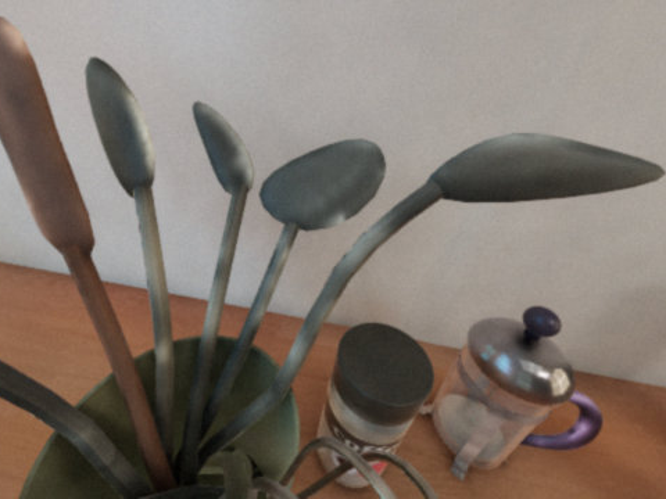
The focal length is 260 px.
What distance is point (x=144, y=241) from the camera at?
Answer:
15.4 centimetres
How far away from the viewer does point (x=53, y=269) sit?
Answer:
39.2 centimetres
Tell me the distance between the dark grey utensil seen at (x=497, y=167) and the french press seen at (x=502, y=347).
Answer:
15.2 centimetres
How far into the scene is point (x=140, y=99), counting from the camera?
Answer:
25.7 centimetres
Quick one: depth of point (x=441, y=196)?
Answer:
12.7 centimetres
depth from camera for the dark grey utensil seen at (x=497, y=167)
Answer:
12.5 centimetres
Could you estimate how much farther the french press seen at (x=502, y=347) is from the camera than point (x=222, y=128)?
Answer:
3.5 centimetres
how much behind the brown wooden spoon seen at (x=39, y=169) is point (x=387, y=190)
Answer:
17.4 centimetres
